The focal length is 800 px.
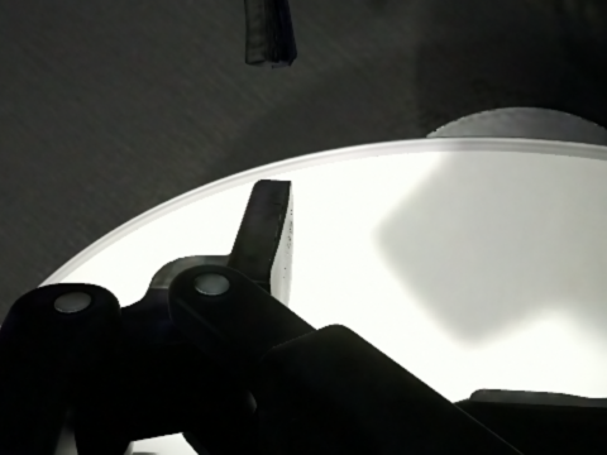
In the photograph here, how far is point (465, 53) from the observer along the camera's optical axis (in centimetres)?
145.1

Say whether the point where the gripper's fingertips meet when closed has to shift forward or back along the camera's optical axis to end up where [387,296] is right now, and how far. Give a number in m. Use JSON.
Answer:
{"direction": "forward", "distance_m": 0.299}

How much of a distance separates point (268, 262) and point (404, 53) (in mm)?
1408

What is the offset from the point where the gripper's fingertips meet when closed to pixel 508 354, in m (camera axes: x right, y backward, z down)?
(0.076, -0.288, 0.077)

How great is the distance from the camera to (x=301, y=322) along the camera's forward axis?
10.6 centimetres

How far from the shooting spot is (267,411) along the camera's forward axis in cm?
9.8

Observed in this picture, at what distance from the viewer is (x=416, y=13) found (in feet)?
4.77

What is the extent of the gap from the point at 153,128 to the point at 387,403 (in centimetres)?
163.0

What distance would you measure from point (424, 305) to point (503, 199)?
0.257ft

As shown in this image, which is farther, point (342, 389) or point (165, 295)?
point (165, 295)

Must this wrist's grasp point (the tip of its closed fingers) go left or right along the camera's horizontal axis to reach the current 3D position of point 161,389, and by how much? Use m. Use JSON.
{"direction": "left", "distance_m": 0.062}

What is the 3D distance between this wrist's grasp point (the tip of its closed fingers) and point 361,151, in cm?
28.0

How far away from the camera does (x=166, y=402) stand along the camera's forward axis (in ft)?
0.38

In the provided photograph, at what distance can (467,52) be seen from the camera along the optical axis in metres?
1.45

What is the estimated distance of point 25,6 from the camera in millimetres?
1665

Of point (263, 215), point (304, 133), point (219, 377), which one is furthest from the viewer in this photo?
point (304, 133)

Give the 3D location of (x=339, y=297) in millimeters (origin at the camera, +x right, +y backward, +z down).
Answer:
(21, -476, 42)

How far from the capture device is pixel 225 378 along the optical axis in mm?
116

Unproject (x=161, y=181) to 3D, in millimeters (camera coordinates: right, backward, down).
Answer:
(-298, -1701, -97)

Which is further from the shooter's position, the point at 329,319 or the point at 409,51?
the point at 409,51

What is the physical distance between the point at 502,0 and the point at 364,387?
1425mm

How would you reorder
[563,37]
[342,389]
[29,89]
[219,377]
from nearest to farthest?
[342,389] < [219,377] < [563,37] < [29,89]

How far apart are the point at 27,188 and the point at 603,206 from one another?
62.25 inches

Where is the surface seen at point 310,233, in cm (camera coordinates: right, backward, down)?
(0.4, -46.9, 0.3)

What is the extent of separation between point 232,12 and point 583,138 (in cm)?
69.9

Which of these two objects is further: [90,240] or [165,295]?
[90,240]

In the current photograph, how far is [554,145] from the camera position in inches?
16.32
